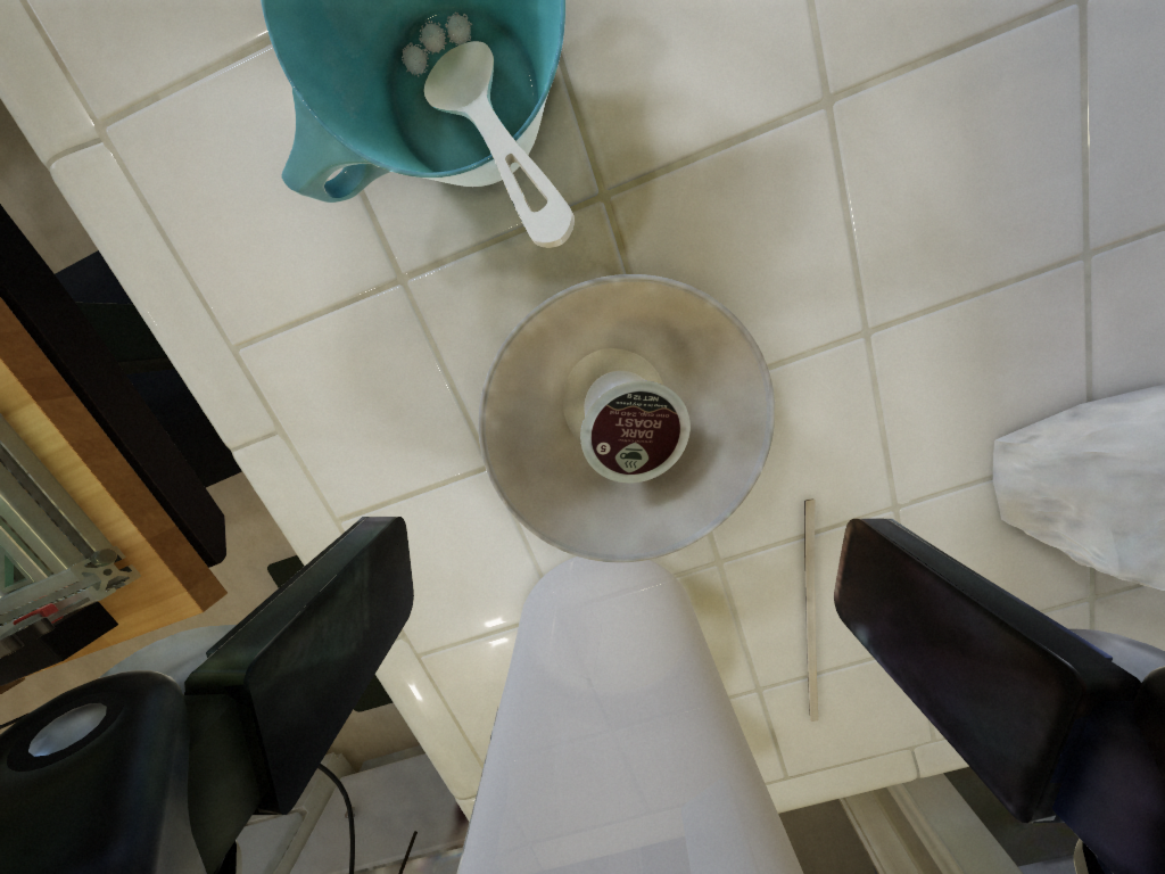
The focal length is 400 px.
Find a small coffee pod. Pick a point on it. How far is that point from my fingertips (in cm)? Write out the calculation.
Where the fingertips would meet: at (617, 528), depth ~ 9.2 cm
Small coffee pod: at (625, 445), depth ~ 18.2 cm
Ahead = object depth - fingertip depth = 18.2 - 9.2 = 9.0 cm
Right of the fingertips ~ 1.1 cm
Down from the fingertips ~ -1.7 cm
Distance = sqrt(ahead**2 + right**2 + down**2) = sqrt(9.0**2 + 1.1**2 + (-1.7)**2) = 9.2 cm
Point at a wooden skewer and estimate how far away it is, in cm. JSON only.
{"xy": [810, 624], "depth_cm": 26.6}
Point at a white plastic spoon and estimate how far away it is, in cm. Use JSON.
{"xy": [463, 64], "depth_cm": 17.6}
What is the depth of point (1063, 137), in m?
0.19
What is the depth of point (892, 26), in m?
0.18
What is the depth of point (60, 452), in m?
0.36
